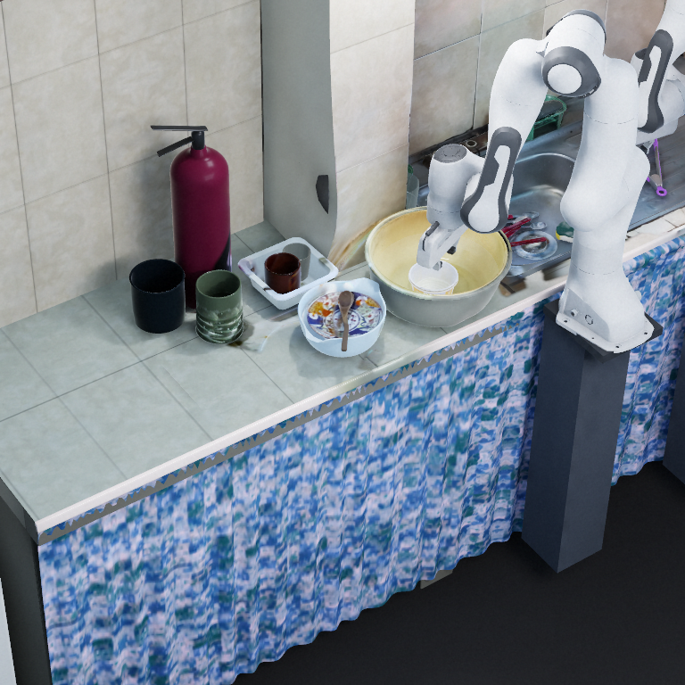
The z-distance from the camera to the magenta cylinder at <198, 211> is 13.8ft.
From the lens, the green ribbed container at <222, 309> is about 14.0ft away.
The black pot at <164, 304> is at a depth of 14.1ft.
The actual distance between the wooden spoon at <345, 300> and the green ribbed container at <222, 309> is close to 0.9ft.
The distance from the camera to the round basin at <443, 315> is 14.2ft.
In camera coordinates, the wooden spoon at <345, 300> has a depth of 14.2ft.
Seen from the camera, pixel <602, 542> lies at a depth of 16.0ft.
